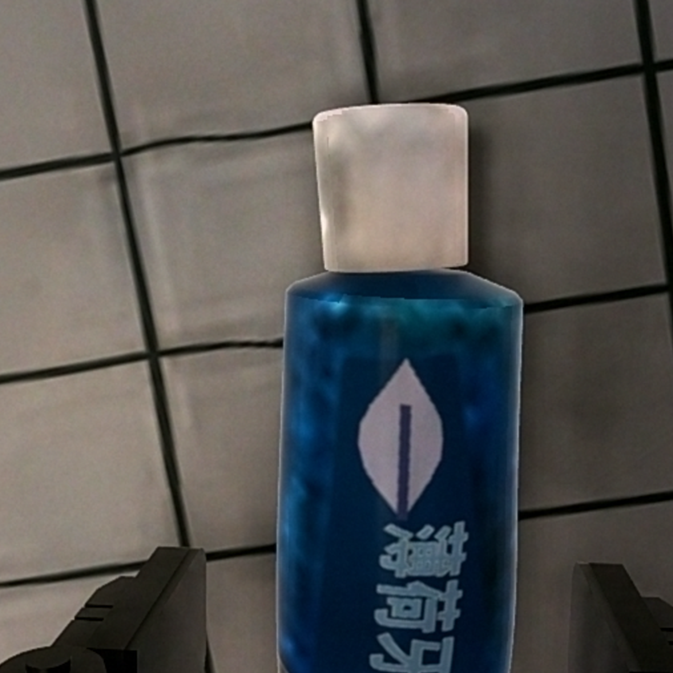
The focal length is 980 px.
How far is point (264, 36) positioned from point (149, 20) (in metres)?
0.021

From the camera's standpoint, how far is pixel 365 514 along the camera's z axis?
0.152m

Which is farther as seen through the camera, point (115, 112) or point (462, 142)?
point (115, 112)

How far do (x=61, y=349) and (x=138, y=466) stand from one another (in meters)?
0.026

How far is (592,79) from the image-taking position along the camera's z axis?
0.555ft

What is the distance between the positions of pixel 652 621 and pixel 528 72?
3.70 inches

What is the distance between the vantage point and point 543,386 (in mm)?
178

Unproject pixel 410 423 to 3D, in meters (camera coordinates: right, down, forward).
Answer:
(0.011, 0.013, 0.147)

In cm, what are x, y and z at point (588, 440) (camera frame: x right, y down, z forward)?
(4.6, 1.9, 17.9)

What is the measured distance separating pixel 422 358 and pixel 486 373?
0.43 inches

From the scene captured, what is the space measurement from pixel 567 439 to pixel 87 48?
11.2cm

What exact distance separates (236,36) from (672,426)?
0.106 meters

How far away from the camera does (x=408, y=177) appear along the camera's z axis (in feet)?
0.476

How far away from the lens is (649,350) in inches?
6.92

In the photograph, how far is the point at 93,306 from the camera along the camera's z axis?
7.17 inches

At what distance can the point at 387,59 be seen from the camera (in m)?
0.171

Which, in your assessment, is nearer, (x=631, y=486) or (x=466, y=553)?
(x=466, y=553)

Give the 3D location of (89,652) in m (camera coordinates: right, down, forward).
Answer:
(-0.029, 0.037, 0.116)

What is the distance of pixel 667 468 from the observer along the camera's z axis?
0.179 metres

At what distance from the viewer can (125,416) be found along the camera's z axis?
0.607 feet
